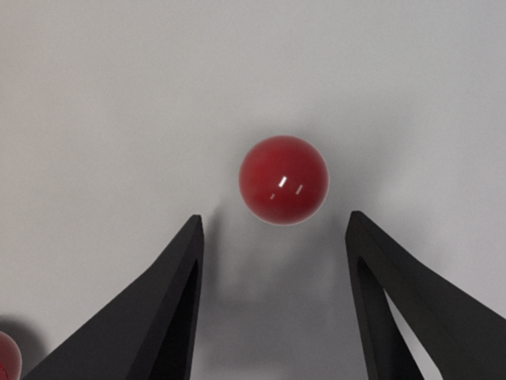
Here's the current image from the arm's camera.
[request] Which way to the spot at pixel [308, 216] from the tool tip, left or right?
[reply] right
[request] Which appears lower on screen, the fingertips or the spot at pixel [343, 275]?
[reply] the spot at pixel [343, 275]
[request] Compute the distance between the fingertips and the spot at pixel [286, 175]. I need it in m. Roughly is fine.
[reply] 0.02
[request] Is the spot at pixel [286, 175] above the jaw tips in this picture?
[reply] yes
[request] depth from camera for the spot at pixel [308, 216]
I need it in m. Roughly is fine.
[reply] 0.12
